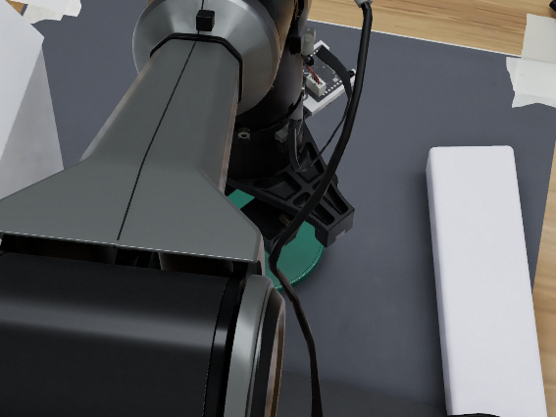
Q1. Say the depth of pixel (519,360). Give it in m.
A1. 0.739 meters

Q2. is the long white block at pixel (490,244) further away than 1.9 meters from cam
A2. nope

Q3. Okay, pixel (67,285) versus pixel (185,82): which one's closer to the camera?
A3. pixel (67,285)

